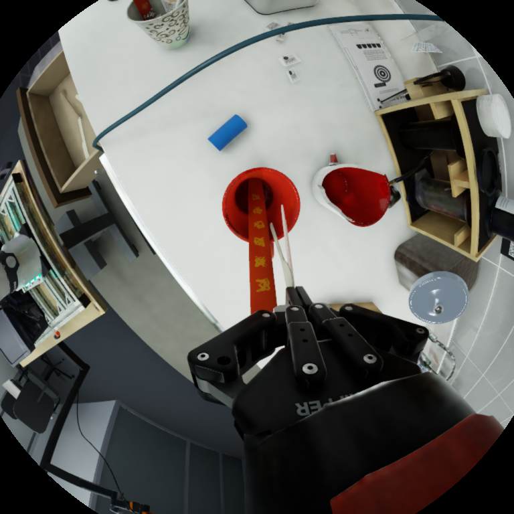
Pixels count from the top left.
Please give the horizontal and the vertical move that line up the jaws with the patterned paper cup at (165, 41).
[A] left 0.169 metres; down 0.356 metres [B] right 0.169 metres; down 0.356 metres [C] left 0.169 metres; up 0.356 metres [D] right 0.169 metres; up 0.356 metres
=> C
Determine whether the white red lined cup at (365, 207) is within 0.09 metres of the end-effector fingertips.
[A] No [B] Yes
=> A
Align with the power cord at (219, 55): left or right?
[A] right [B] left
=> B
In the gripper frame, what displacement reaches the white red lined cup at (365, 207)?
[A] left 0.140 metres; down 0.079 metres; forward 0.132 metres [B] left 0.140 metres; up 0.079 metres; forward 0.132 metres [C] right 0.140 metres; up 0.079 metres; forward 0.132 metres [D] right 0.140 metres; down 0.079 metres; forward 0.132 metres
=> C
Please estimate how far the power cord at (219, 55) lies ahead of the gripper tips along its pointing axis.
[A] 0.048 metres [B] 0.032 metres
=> A
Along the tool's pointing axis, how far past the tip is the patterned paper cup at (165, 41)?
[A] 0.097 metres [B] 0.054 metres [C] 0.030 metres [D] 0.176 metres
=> A
